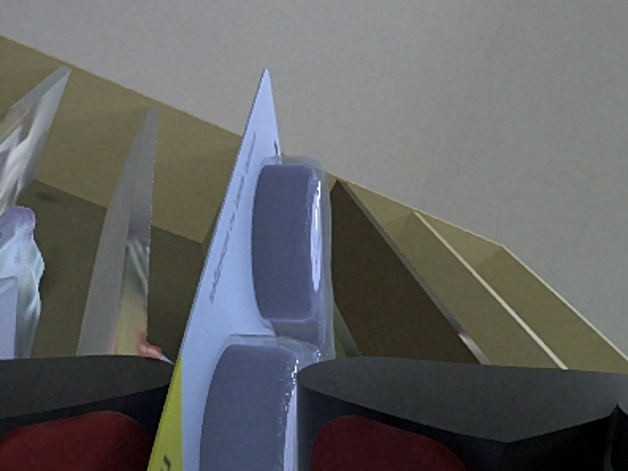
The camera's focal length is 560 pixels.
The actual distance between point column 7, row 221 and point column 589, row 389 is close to 19.9 inches.
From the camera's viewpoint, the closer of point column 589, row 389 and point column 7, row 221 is point column 589, row 389.
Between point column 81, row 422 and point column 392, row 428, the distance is 1.7 inches.
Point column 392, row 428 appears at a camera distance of 2.9 inches.
